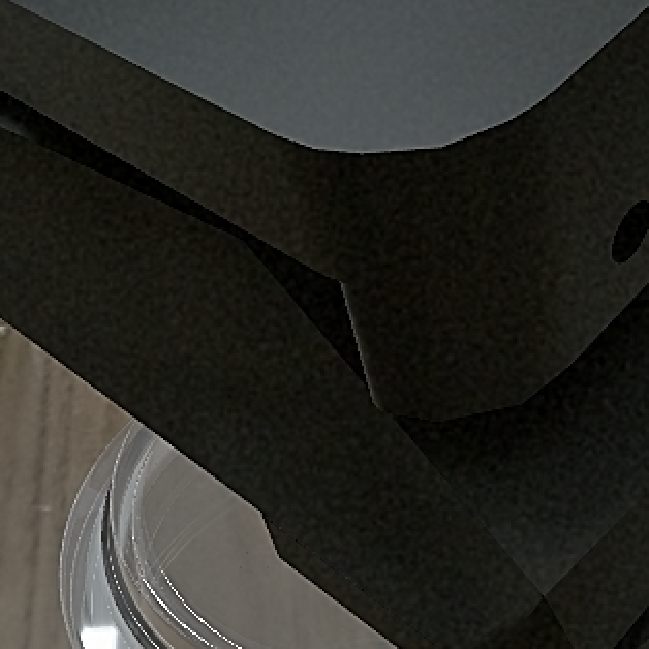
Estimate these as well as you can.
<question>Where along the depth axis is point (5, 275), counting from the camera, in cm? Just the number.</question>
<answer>7.0</answer>
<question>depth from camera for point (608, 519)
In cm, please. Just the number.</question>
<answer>4.5</answer>
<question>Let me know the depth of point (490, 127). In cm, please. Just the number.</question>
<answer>3.3</answer>
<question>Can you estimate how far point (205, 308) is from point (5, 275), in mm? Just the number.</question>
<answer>19</answer>
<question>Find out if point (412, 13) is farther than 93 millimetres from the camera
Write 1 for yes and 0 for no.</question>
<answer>0</answer>
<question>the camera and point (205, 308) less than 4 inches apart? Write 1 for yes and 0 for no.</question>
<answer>1</answer>
